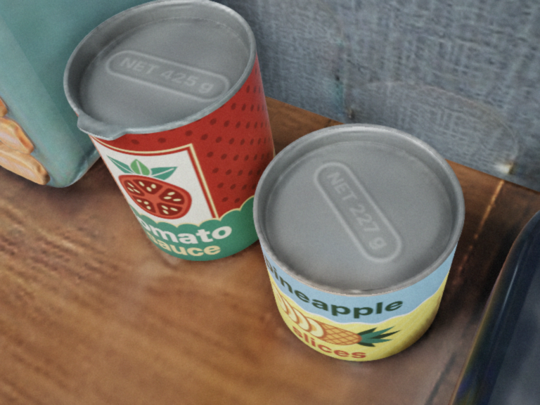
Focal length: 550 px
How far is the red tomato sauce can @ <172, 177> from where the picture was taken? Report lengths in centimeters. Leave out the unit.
18.7
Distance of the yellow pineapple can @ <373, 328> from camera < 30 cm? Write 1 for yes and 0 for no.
1
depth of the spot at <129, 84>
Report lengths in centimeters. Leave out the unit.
19.2
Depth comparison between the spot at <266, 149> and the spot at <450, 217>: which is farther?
spot at <266, 149>
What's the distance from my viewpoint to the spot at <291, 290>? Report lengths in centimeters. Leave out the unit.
17.4
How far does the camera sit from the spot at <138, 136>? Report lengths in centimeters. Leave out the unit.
17.1
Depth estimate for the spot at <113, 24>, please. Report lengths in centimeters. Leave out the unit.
20.4
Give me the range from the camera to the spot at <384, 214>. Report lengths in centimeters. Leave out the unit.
18.0
